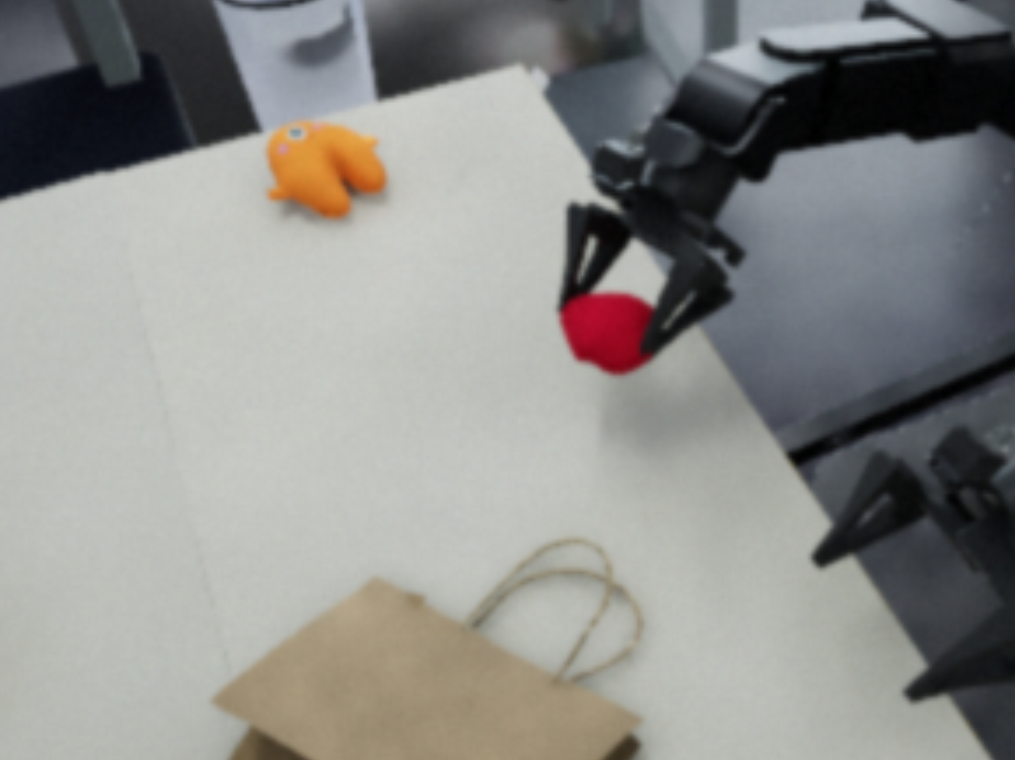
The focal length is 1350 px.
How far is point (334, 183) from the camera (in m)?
1.156
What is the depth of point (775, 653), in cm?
85.2
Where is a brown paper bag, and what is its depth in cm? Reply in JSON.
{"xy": [369, 709], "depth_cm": 77.6}
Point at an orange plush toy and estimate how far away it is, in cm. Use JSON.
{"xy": [320, 155], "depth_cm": 116.2}
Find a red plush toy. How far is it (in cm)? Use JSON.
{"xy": [603, 330], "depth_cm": 91.4}
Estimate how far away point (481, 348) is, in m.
1.050
